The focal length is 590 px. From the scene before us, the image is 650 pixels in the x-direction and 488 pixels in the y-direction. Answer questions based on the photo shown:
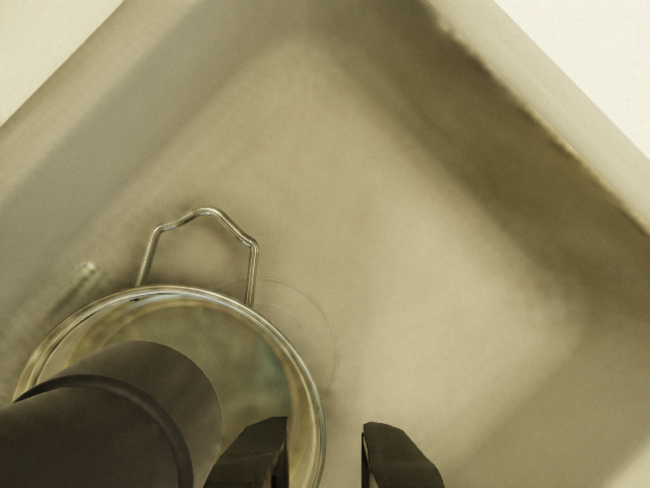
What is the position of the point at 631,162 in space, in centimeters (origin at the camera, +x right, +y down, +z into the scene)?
(7.4, -2.0, 14.3)

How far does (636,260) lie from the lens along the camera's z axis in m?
0.16

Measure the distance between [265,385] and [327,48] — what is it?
4.71 inches

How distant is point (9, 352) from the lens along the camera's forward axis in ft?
0.68

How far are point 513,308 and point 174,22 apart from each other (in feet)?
0.49

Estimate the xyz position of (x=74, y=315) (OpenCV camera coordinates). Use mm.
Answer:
(-76, 22, 180)

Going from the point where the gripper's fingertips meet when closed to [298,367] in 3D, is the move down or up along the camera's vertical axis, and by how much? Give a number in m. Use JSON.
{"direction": "up", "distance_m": 0.023}

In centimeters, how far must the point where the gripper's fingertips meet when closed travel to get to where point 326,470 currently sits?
5.1

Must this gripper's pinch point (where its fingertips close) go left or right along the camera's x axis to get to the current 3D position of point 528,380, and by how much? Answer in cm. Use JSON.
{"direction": "right", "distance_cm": 7.0}

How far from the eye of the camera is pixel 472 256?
21.5 centimetres

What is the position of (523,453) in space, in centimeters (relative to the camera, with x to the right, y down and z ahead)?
(6.1, 6.4, 18.2)

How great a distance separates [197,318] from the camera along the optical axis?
0.21 metres

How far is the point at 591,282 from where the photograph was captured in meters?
0.19

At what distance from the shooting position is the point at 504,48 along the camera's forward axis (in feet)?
0.46

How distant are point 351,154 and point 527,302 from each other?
8.3cm

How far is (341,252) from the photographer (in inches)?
8.41

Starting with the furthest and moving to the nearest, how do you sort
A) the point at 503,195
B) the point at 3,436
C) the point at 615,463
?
the point at 503,195 → the point at 615,463 → the point at 3,436

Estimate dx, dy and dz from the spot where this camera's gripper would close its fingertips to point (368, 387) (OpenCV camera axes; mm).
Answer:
(16, -9, 44)

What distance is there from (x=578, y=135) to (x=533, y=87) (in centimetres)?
1.6

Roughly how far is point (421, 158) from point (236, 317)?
8.7 centimetres

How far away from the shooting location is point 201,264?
21.3cm

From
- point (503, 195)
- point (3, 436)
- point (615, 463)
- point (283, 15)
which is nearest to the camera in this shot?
point (3, 436)

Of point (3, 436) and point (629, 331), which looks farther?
point (629, 331)

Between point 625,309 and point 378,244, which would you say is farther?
point 378,244

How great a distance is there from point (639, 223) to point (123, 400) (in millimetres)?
137

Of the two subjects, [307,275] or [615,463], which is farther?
[307,275]

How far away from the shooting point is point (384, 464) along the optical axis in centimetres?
13.9
